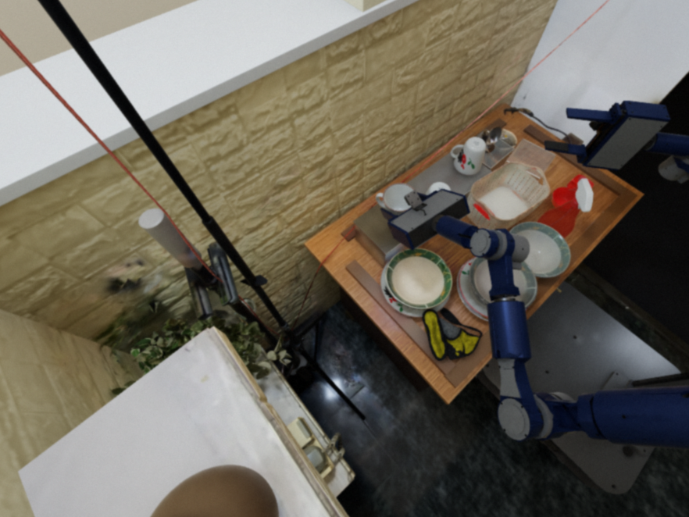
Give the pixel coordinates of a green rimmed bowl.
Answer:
[408, 282]

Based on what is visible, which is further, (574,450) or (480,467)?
(480,467)

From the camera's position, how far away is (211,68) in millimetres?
542

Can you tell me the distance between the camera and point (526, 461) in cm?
134.7

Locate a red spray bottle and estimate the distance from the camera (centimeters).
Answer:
(569, 214), 88.7 centimeters

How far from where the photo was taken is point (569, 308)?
1241mm

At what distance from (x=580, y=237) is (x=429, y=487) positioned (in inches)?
42.70

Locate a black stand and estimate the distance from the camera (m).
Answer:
(84,52), 0.298 m

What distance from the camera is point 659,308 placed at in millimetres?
1596

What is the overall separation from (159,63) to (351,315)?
4.182 feet

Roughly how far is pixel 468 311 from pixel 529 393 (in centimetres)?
41.6

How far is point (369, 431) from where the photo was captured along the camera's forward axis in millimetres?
1418

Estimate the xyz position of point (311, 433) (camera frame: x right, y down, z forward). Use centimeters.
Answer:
(-7.1, 39.6, 77.5)

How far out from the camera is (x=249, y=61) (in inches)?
21.58

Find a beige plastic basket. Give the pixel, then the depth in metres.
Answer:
(494, 188), 1.090 metres

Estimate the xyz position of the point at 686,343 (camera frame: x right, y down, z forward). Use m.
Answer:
(1.602, 0.397, 1.513)

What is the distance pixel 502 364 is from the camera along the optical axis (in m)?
0.54

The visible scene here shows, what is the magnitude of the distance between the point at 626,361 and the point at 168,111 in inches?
59.98

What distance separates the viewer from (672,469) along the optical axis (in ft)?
4.30

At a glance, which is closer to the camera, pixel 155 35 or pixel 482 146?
pixel 155 35

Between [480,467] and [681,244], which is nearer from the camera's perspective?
[480,467]
